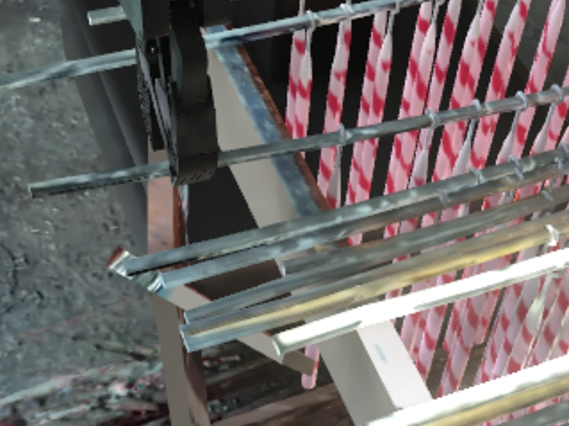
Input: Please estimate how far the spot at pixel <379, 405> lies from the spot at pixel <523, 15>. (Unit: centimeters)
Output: 50.1
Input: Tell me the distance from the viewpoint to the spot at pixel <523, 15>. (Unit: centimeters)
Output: 102.7
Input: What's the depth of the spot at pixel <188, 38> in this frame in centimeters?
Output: 62.4
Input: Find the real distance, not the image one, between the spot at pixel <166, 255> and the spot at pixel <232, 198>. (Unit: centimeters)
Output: 59.7
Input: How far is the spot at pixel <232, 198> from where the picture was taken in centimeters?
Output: 129.7
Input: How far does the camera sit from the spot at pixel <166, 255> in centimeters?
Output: 70.1
